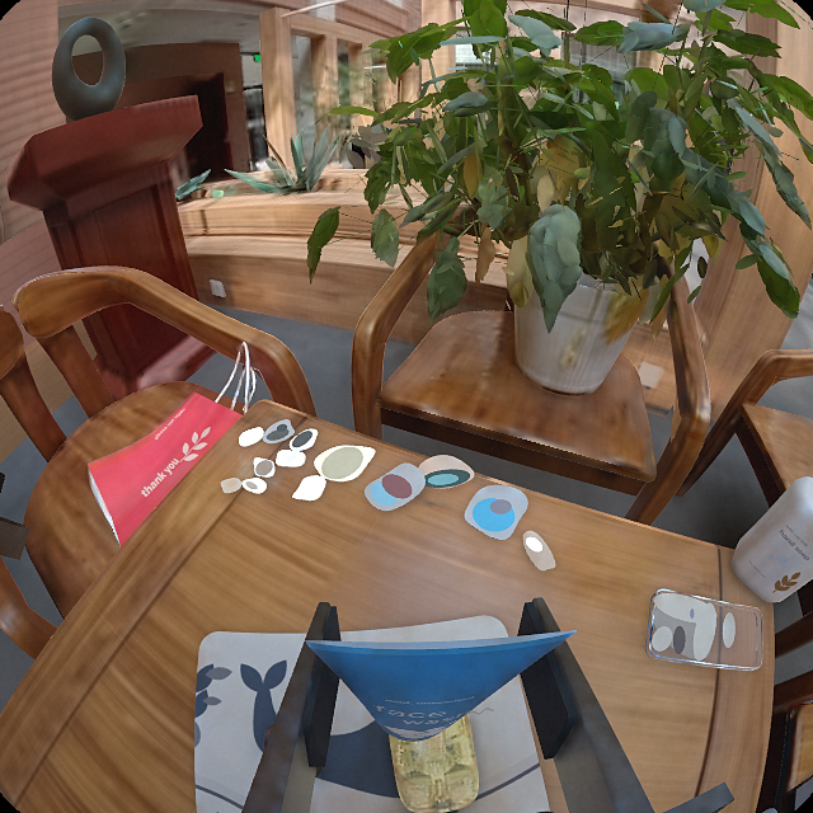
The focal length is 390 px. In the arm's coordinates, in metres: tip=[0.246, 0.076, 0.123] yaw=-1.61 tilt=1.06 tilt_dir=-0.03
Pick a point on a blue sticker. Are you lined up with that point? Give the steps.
Blue sticker: at (507, 506)
Where the gripper would land if lowered vertically: (419, 685)
Error right in the image ≈ 0.091 m
Error up in the image ≈ 0.174 m
Image right, in the arm's axes = (cos(yaw), sin(yaw)) = (cos(-1.61), sin(-1.61)) = (-0.039, -0.999)
Image up, in the arm's axes = (-sin(yaw), cos(yaw)) = (0.999, -0.039)
Move = error right · image right + error up · image up = 0.091 · (-0.039, -0.999) + 0.174 · (0.999, -0.039) = (0.170, -0.098) m
Goal = tip + move = (0.246, 0.076) + (0.170, -0.098) = (0.416, -0.022) m
Distance to move = √(0.170² + (-0.098)²) = 0.196 m
Lined up (within 0.02 m)? 0.196 ≥ 0.02, so no
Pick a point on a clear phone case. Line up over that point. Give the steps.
Clear phone case: at (696, 637)
Where the gripper would land if lowered vertically: (419, 685)
Error right in the image ≈ 0.256 m
Error up in the image ≈ 0.000 m
Image right, in the arm's axes = (cos(yaw), sin(yaw)) = (cos(-1.61), sin(-1.61)) = (-0.039, -0.999)
Image up, in the arm's axes = (-sin(yaw), cos(yaw)) = (0.999, -0.039)
Move = error right · image right + error up · image up = 0.256 · (-0.039, -0.999) + 0.000 · (0.999, -0.039) = (-0.010, -0.256) m
Goal = tip + move = (0.246, 0.076) + (-0.010, -0.256) = (0.236, -0.180) m
Distance to move = √((-0.010)² + (-0.256)²) = 0.256 m
Lined up to begin with (within 0.02 m)? 0.256 ≥ 0.02, so no
